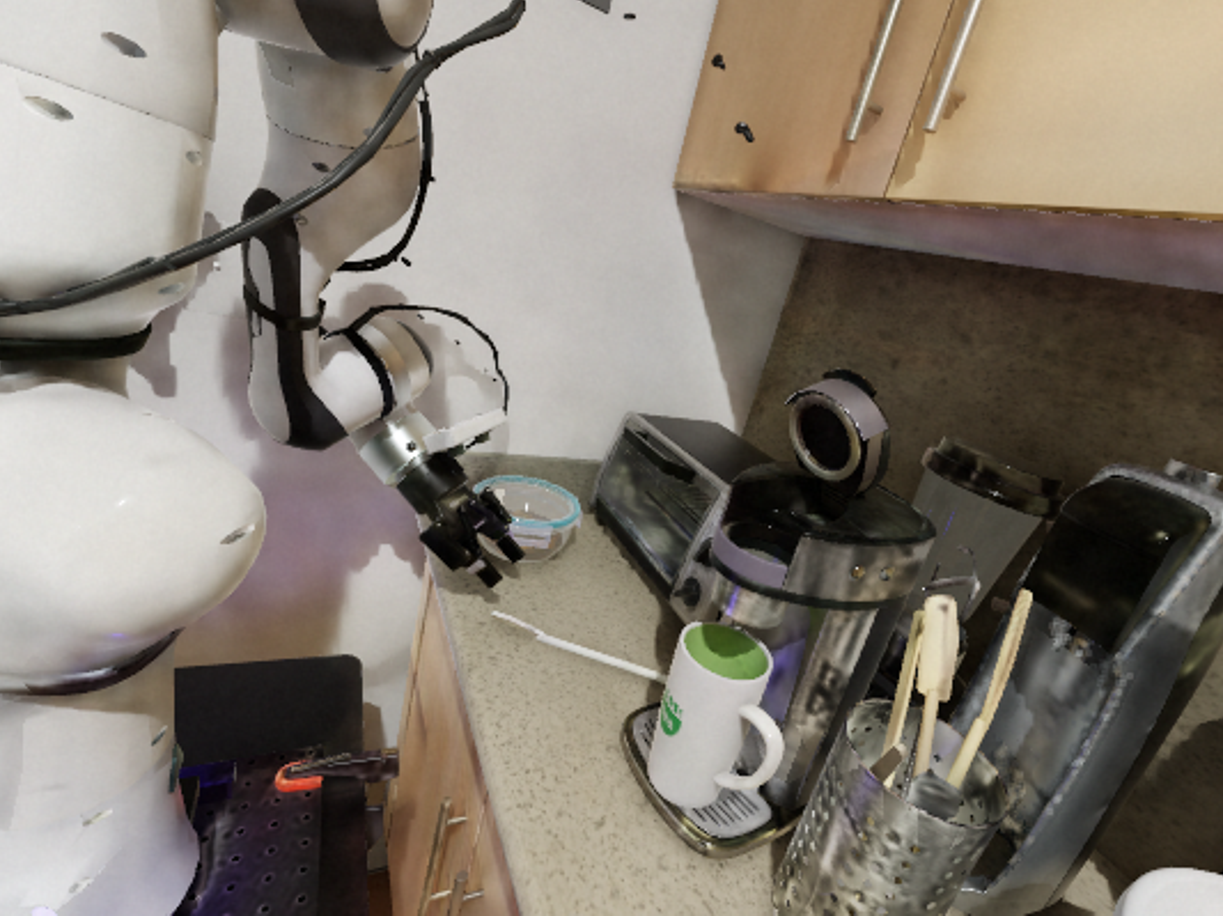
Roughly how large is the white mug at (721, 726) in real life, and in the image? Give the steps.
Physical size: about 15.7 cm
Edge pixels: (704, 805), (743, 631)
Size in pixels = sqrt((743 - 704)^2 + (805 - 631)^2) = 178 px
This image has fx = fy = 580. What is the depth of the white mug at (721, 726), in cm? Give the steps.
Distance from the camera = focal length * physical size / size in pixels = 580 * 15.7 / 178 = 51.2 cm
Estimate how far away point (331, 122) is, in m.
0.428
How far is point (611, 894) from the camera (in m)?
0.462
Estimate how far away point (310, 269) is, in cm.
48.6
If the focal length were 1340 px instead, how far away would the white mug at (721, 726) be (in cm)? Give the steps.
Distance from the camera = focal length * physical size / size in pixels = 1340 * 15.7 / 178 = 118.2 cm
